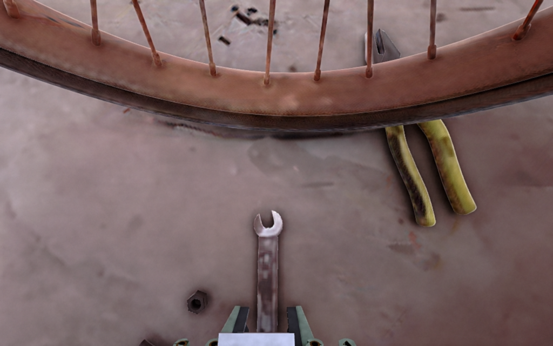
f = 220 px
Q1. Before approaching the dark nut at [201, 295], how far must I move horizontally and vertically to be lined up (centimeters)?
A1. 6.0 cm left and 1.5 cm up, then it's aligned.

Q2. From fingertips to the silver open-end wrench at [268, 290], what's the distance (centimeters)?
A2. About 2.3 cm.

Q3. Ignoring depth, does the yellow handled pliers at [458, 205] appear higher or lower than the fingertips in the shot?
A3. The yellow handled pliers at [458, 205] is higher in the shot.

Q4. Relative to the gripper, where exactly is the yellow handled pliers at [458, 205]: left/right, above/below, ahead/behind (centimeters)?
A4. It's 17.2 cm right, 9.5 cm up and 0.6 cm forward.

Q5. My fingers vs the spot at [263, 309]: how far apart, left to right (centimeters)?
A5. Probably 0.4 cm left.

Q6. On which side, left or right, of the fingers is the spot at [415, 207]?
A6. Right, as far as I can tell.

